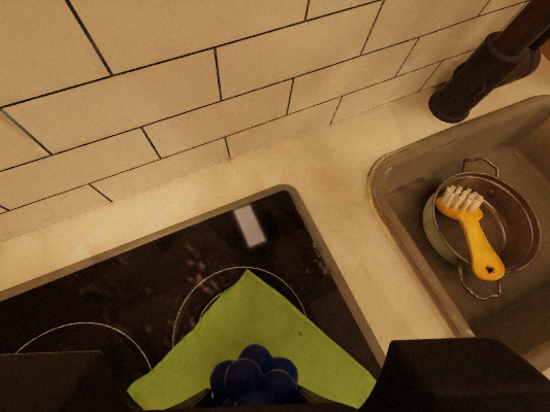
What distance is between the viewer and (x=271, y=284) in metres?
0.199

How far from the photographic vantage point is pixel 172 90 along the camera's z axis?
0.146 metres

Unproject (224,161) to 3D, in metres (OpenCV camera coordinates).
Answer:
(-0.043, -0.038, 0.234)

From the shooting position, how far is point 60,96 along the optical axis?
0.393 feet

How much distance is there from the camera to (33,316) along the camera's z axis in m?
0.176

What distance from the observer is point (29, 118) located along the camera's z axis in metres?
0.122

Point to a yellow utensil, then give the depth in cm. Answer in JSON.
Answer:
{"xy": [446, 205], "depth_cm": 28.7}

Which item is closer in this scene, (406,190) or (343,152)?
(343,152)

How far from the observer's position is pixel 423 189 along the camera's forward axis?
1.030 feet

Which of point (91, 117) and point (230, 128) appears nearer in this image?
point (91, 117)

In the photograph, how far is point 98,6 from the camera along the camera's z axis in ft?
0.321

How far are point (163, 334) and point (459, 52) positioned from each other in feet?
1.057

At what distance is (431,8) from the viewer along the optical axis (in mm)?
183

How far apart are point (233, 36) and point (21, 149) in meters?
0.122

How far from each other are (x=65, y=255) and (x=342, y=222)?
209 mm

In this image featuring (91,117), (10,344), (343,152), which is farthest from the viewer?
(343,152)

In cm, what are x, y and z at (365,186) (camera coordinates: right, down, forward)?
(7.5, -1.6, 23.9)
